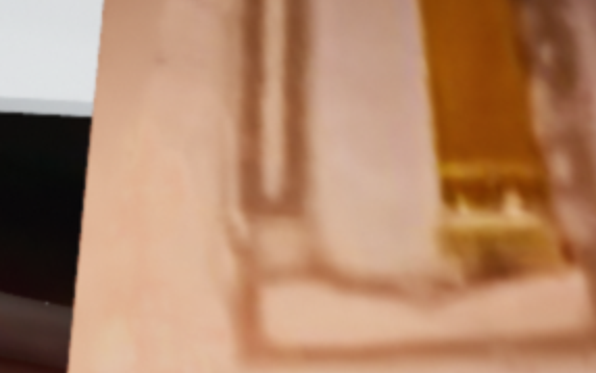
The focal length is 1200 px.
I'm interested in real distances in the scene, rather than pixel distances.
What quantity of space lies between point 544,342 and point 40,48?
6.8 centimetres

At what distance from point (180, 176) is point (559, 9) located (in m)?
0.051

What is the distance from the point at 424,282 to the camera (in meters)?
0.124

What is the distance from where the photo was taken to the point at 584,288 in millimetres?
124

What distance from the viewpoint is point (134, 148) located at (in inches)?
5.22

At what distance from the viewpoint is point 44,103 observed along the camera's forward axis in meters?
0.139

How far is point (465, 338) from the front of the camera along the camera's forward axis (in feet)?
0.396

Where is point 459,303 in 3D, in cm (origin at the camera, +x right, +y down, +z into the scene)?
(1.6, 1.2, 12.3)

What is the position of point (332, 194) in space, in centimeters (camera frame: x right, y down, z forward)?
(0.4, 0.1, 12.9)

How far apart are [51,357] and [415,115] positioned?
0.076m

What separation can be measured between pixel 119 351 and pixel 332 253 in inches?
0.94

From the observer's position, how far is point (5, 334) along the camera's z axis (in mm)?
175

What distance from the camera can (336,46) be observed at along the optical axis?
14.0 cm

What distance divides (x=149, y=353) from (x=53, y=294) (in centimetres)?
5.1

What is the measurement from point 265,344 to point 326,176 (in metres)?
0.021

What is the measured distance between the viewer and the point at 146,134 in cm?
13.4

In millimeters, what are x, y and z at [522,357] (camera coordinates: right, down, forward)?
(22, 17, 120)

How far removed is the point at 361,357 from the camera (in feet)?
0.392
